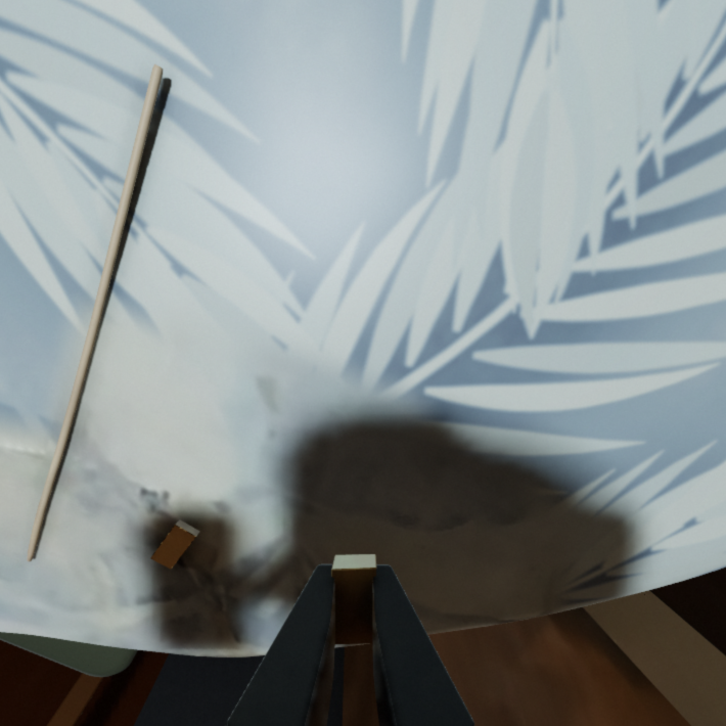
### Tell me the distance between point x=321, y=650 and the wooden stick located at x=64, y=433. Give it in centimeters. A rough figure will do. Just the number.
14

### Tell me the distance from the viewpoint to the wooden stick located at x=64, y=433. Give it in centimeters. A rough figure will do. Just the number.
15

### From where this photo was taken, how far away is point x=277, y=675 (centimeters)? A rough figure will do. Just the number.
6

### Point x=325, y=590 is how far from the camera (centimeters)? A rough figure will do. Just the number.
8

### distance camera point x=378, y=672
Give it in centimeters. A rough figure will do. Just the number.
7

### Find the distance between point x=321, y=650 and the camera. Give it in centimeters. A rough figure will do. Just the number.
6

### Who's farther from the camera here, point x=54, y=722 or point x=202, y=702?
point x=54, y=722

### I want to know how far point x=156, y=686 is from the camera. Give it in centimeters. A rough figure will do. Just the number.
27

